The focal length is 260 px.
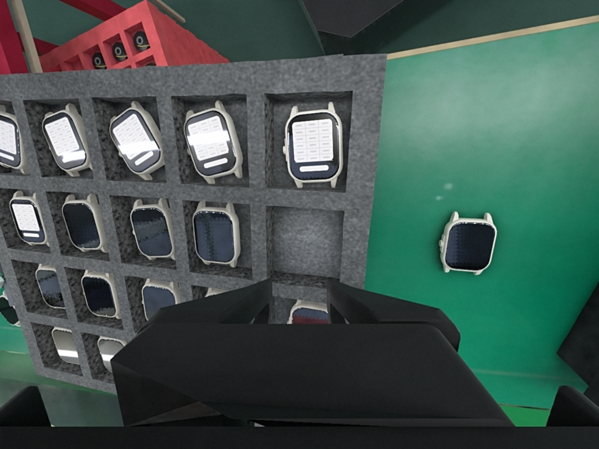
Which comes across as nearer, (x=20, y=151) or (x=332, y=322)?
(x=332, y=322)

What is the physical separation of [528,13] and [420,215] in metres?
0.960

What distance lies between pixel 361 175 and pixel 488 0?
3.282ft

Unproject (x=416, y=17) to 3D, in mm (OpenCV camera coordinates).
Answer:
(333, -590, 727)

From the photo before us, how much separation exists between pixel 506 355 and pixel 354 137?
0.265 m

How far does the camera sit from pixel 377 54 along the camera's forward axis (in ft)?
0.475

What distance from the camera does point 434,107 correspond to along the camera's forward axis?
20.9 centimetres

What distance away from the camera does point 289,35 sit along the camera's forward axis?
88.4 cm

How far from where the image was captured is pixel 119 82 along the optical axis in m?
0.183

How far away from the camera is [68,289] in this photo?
0.251m

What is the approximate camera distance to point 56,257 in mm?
243

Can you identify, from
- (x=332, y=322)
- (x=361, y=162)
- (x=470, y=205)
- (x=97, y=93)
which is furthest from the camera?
(x=470, y=205)

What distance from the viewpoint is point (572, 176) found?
20.1cm

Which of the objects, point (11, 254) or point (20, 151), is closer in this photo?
point (20, 151)

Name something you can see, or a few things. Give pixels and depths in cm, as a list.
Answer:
- beige smartwatch (215, 233): 20.7 cm
- watch (308, 134): 17.1 cm

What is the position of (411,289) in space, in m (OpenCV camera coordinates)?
(0.111, 0.065, 0.254)

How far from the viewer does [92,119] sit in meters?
0.195

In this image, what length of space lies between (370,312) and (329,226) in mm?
136
